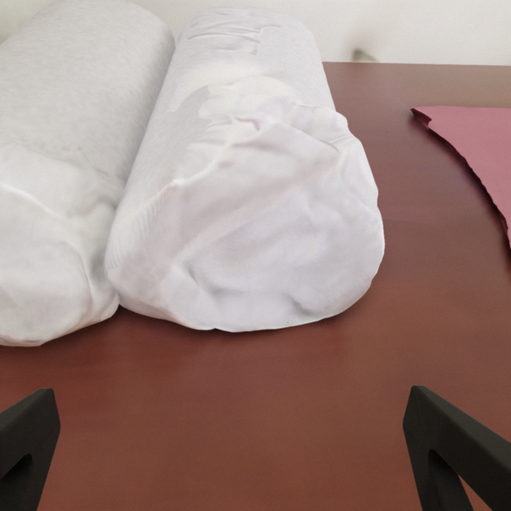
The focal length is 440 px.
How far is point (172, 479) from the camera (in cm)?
17.8
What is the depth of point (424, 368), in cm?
22.3
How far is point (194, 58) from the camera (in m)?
0.30
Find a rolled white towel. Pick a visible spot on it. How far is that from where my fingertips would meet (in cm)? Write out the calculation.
Where the fingertips would meet: pixel (233, 405), depth ~ 11.1 cm
Rolled white towel: pixel (215, 175), depth ~ 16.1 cm
Ahead = object depth - fingertip depth = 16.1 - 11.1 = 5.0 cm
Right of the fingertips ~ -0.9 cm
Down from the fingertips ~ -6.7 cm
Total distance = sqrt(ahead**2 + right**2 + down**2) = sqrt(5.0**2 + (-0.9)**2 + (-6.7)**2) = 8.4 cm
